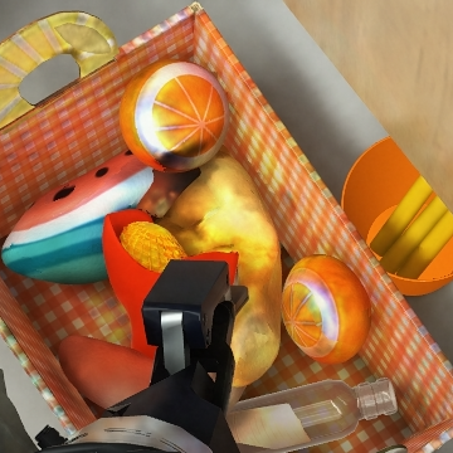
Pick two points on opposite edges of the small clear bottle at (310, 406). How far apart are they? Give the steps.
True span ~ 3.1 cm
Edge pixels: (305, 385), (319, 443)
Span in pixels = sqrt((319 - 305)**2 + (443 - 385)**2) = 60 px
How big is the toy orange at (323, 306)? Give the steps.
True span ~ 5.6 cm
Edge pixels: (295, 263), (356, 354)
Span in pixels = sqrt((356 - 295)**2 + (354 - 263)**2) = 110 px
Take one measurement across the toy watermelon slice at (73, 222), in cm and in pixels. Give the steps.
True span ~ 6.8 cm
Edge pixels: (46, 281), (100, 165)
Span in pixels = sqrt((100 - 46)**2 + (281 - 165)**2) = 128 px
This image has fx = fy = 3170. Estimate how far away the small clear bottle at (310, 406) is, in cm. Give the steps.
Distance from the camera = focal length * true span / span in pixels = 3170 * 3.1 / 60 = 163.8 cm
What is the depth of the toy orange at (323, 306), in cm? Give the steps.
Distance from the camera = focal length * true span / span in pixels = 3170 * 5.6 / 110 = 161.4 cm
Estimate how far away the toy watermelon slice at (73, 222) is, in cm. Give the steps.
Distance from the camera = focal length * true span / span in pixels = 3170 * 6.8 / 128 = 168.4 cm
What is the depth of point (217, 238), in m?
1.604
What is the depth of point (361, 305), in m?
1.574
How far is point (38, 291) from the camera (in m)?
1.652
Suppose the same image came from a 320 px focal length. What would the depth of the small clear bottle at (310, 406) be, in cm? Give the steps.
Distance from the camera = focal length * true span / span in pixels = 320 * 3.1 / 60 = 16.5 cm
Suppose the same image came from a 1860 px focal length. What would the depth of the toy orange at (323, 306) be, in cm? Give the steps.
Distance from the camera = focal length * true span / span in pixels = 1860 * 5.6 / 110 = 94.7 cm
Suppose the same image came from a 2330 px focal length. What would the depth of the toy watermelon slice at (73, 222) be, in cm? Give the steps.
Distance from the camera = focal length * true span / span in pixels = 2330 * 6.8 / 128 = 123.8 cm
